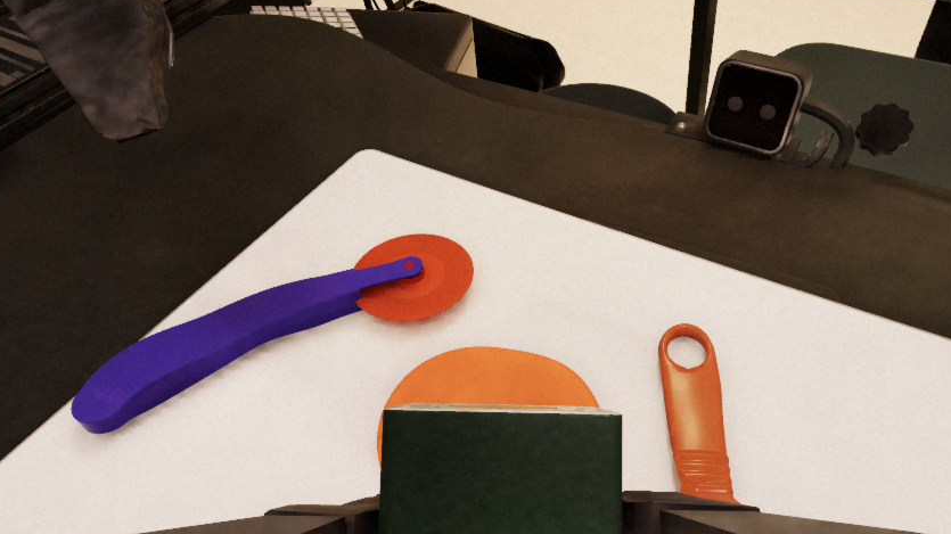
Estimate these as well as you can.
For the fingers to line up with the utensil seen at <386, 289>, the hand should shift 5.4 cm left.
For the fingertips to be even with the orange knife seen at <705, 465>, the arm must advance 13.2 cm.
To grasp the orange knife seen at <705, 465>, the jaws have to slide right.
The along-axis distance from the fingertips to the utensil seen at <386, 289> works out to 21.4 cm.
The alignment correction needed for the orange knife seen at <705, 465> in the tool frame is 7.7 cm right and 5.3 cm down.
